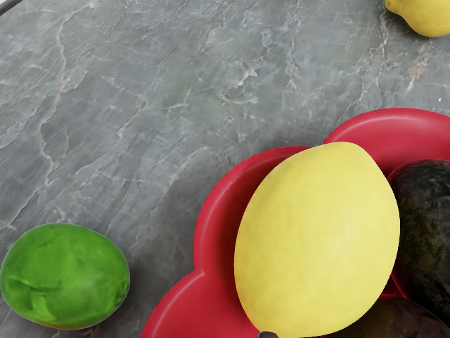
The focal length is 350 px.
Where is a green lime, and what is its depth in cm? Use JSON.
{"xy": [77, 261], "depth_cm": 16.4}
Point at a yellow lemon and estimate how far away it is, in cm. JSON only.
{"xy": [294, 289], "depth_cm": 12.4}
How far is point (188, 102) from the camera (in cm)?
25.9
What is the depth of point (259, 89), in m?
0.261
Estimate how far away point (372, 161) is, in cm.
14.2
